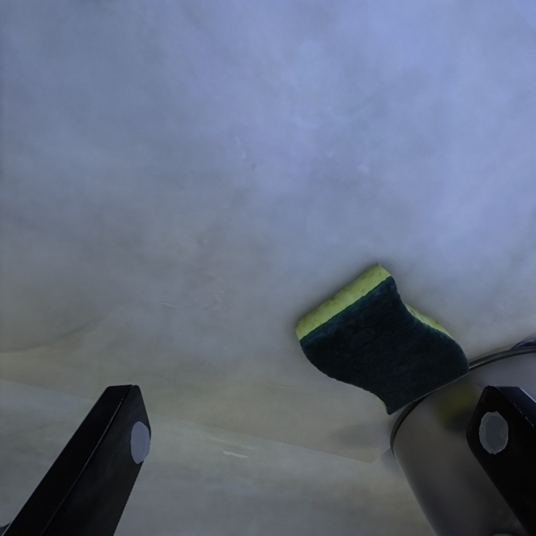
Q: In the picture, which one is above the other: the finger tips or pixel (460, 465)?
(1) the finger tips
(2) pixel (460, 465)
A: 1
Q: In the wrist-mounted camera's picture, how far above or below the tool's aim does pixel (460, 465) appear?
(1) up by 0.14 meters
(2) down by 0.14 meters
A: 2
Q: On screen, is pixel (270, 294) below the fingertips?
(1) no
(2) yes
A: 1
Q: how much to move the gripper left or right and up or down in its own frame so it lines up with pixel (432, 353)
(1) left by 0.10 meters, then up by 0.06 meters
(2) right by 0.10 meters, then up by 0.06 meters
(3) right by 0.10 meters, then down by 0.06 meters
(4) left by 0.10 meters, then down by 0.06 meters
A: 3
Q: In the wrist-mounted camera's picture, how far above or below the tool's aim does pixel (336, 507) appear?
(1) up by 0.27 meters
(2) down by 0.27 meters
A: 2
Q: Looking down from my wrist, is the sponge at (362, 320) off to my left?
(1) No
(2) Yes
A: 1
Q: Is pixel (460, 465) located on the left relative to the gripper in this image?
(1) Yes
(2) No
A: 2
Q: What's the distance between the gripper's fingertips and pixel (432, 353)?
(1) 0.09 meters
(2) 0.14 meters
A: 2
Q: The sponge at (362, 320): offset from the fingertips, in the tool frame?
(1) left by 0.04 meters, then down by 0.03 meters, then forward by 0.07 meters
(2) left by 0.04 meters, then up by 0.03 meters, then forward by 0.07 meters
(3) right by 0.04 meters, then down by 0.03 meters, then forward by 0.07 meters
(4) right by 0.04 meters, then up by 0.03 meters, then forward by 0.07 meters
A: 3
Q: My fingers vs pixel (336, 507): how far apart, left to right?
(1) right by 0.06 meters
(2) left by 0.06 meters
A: 1
